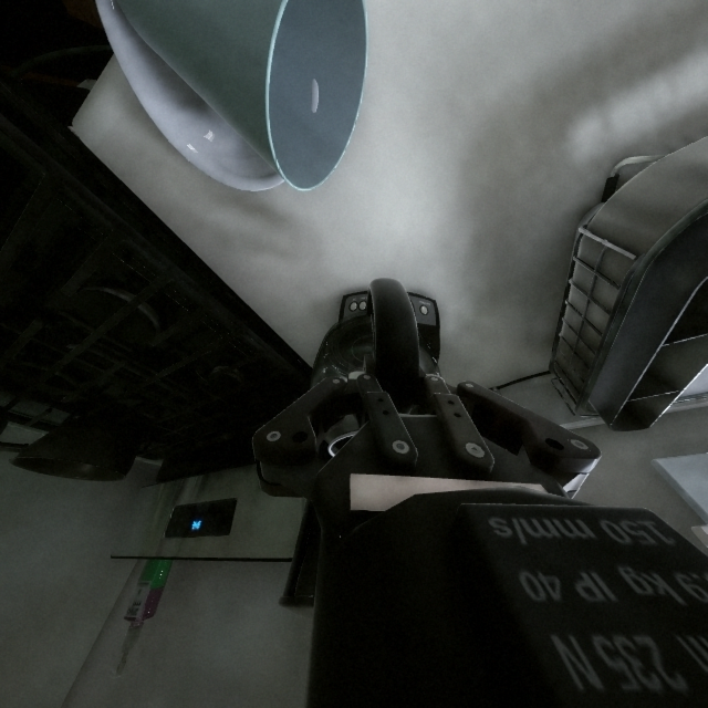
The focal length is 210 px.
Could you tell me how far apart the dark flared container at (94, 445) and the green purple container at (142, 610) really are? 38.2 cm
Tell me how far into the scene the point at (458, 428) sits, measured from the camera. 8.1 cm
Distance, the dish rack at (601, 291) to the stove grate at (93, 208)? 50.3 cm
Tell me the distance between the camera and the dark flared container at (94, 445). 47.0 cm
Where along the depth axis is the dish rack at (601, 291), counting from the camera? 20.2 cm
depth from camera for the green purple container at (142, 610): 46.2 cm
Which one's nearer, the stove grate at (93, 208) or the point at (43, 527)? the stove grate at (93, 208)
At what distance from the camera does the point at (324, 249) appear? 25.9 cm
